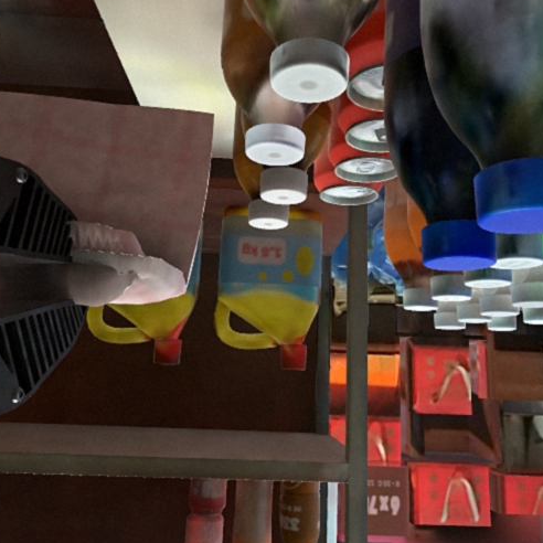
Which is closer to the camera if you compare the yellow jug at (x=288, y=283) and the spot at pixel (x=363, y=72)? the spot at pixel (x=363, y=72)
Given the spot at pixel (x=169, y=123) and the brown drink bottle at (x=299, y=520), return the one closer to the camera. the spot at pixel (x=169, y=123)
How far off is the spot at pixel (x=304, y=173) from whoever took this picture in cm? 37 cm
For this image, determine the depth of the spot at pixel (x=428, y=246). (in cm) 23 cm
